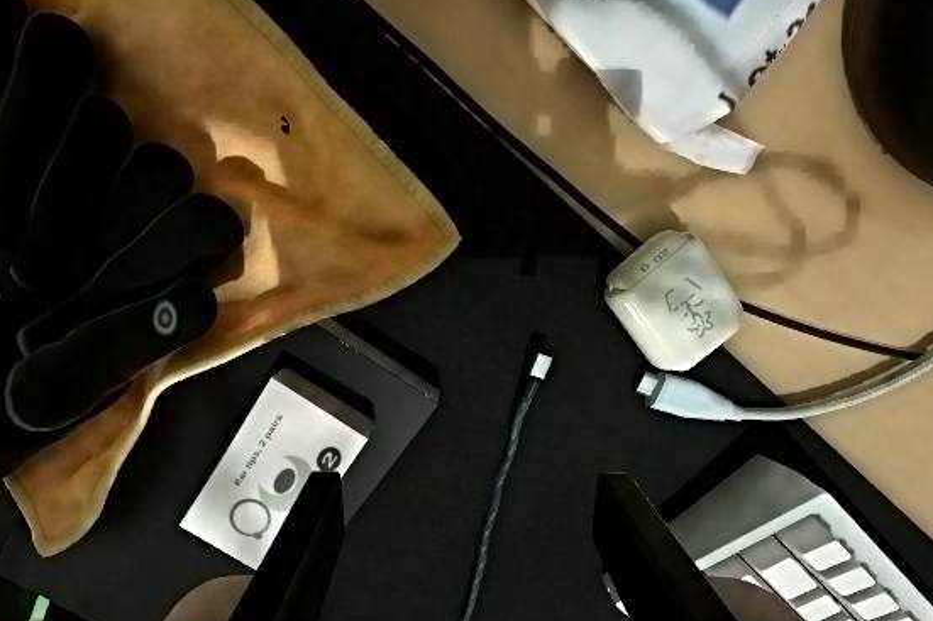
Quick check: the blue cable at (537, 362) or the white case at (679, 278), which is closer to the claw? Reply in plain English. The blue cable, it's closer.
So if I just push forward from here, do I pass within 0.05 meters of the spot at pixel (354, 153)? Nope.
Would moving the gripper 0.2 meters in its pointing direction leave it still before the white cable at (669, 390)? Nope.
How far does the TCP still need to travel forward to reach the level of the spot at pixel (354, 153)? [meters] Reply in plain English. 0.073 meters.
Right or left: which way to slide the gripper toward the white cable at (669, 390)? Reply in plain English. Right, judging by the image.
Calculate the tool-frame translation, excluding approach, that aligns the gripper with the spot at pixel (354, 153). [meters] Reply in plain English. It's 0.044 meters left and 0.103 meters up in the gripper's frame.
